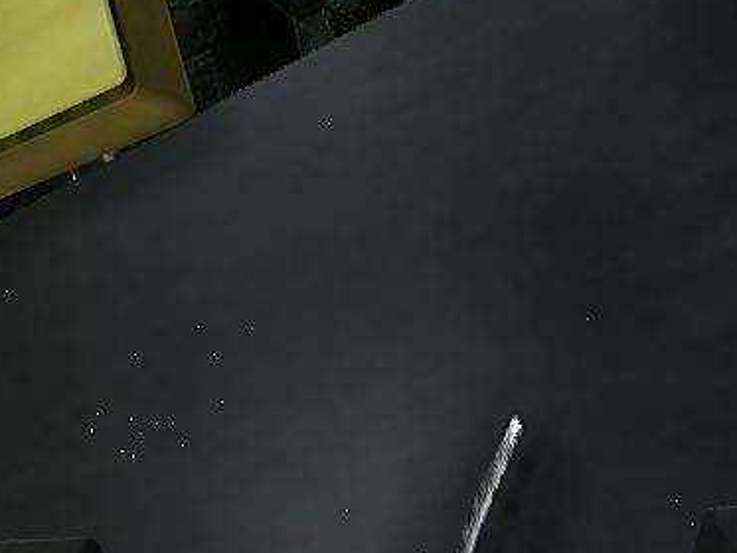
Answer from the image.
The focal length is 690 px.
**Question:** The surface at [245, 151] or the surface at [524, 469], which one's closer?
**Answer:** surface at [524, 469]

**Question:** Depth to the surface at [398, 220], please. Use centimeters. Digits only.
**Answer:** 16.8

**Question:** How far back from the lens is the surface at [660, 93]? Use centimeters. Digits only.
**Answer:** 14.7

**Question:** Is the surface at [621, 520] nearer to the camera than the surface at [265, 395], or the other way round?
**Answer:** surface at [621, 520]

